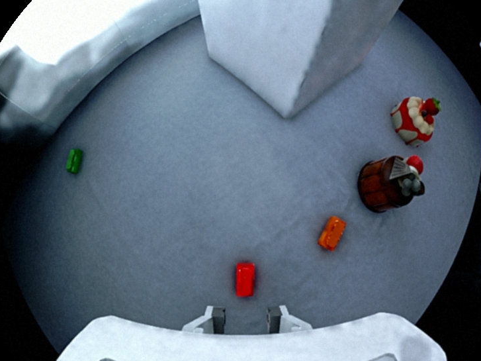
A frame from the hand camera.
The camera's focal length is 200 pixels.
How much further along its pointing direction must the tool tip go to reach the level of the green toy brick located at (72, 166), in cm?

4.3 cm

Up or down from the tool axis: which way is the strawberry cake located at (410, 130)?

up

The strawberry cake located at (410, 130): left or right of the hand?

right

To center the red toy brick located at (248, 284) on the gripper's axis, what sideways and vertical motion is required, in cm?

0.2 cm right, 1.7 cm up

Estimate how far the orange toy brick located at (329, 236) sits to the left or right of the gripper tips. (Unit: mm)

80 mm right

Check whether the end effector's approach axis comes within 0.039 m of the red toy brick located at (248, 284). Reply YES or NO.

YES

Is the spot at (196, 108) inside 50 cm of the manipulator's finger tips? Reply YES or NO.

YES

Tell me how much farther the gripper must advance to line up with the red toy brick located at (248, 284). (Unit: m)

0.023 m

